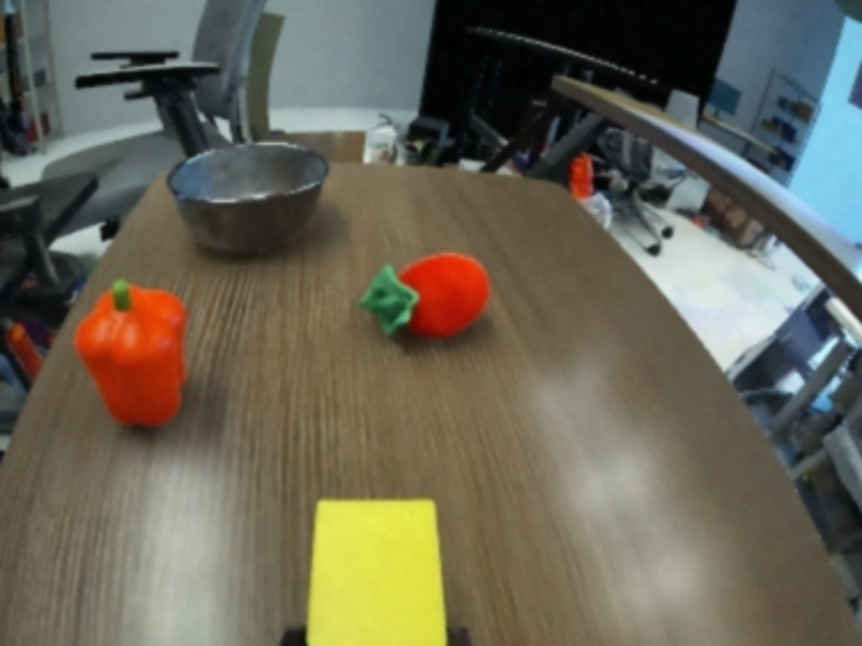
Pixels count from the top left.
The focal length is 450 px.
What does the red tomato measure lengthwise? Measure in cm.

It measures roughly 6.4 centimeters.

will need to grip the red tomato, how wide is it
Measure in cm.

About 4.1 centimeters.

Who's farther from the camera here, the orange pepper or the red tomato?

The red tomato is the farther one.

